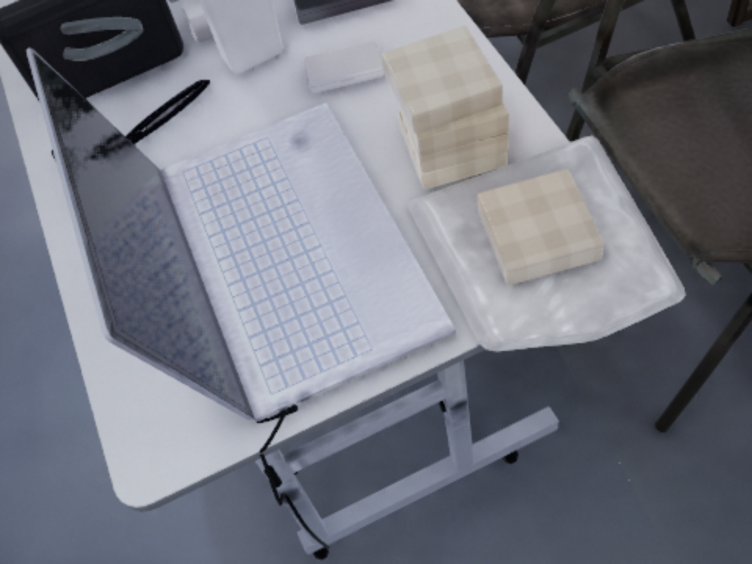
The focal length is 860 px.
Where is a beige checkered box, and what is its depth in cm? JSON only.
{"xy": [517, 213], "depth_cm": 87.0}
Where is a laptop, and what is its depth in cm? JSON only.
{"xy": [337, 287], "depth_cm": 90.1}
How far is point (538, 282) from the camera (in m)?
0.863
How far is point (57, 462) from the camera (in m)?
1.608
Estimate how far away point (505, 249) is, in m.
0.849
